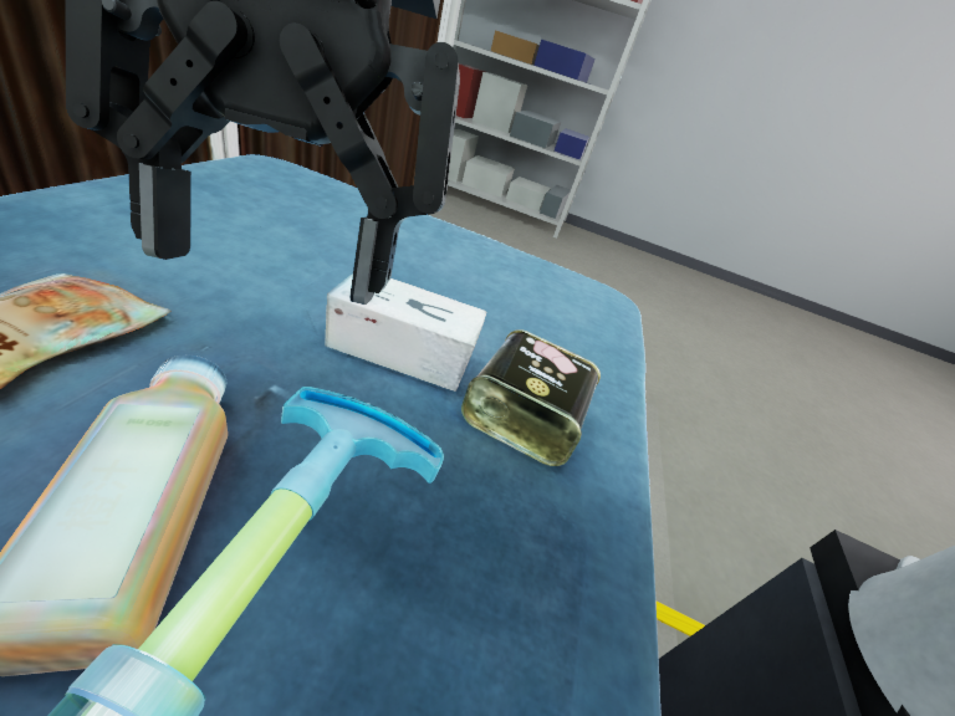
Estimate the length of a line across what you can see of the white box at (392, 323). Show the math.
True span ≈ 12.9 cm
Opposite edges: (327, 301), (472, 351)
Span in pixels = √((472 − 327)² + (351 − 301)²) = 153 px
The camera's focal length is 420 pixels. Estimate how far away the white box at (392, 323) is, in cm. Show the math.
Distance = focal length × true span / span in pixels = 420 × 12.9 / 153 = 35.4 cm
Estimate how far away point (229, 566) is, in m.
0.130
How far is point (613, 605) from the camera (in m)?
0.260
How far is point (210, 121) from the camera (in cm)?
17.6
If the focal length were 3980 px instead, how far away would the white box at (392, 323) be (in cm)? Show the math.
Distance = focal length × true span / span in pixels = 3980 × 12.9 / 153 = 335.6 cm
